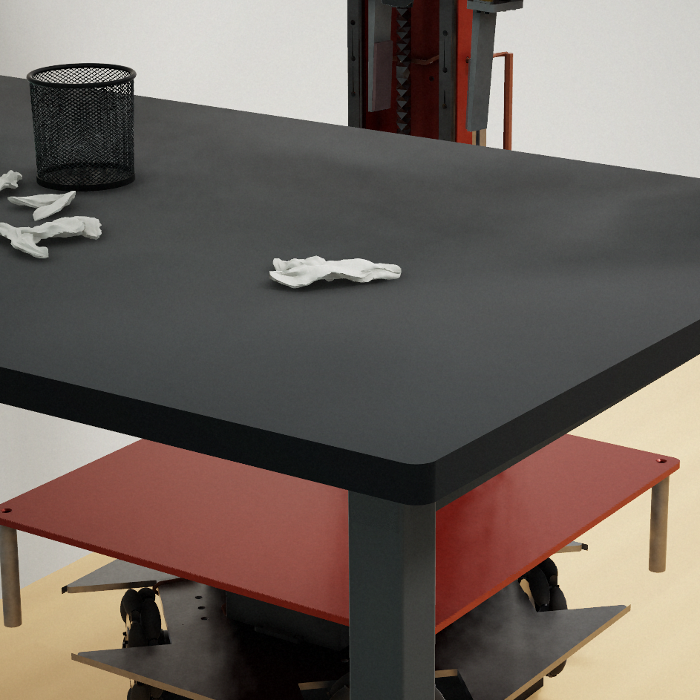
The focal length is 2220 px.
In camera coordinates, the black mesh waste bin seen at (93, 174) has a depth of 1.85 m.
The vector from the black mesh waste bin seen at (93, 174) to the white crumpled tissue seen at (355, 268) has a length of 0.35 m.
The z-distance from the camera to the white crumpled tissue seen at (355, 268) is 1.59 m.
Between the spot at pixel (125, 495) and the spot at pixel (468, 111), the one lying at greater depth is the spot at pixel (125, 495).
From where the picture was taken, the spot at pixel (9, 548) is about 2.42 m away.
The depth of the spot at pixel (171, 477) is 2.51 m.
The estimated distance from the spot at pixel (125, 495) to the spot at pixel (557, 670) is 0.53 m.
